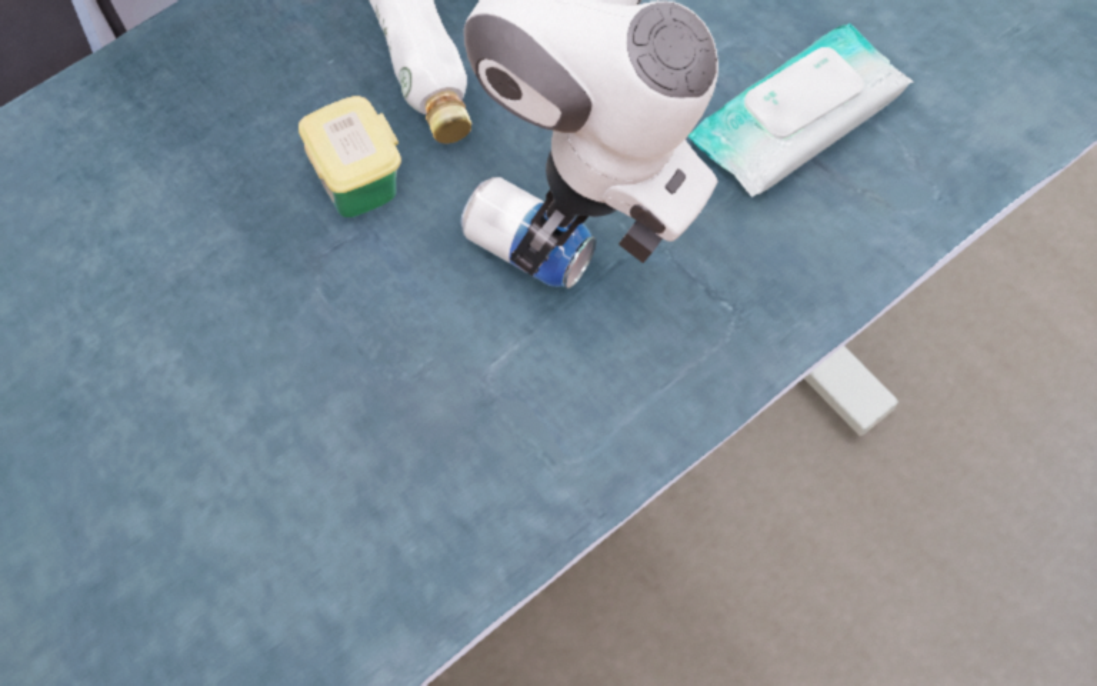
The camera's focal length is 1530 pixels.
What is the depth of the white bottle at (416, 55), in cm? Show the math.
Actual size ≈ 6.1 cm
Opposite edges: (393, 64), (452, 42)
Size in the image = √((452 − 393)² + (64 − 42)²) = 63 px
Distance = focal length × actual size ÷ size in the image = 1530 × 6.1 ÷ 63 = 148.1 cm
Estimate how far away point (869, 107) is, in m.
1.47
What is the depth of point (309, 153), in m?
1.40
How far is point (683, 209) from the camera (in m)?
1.18
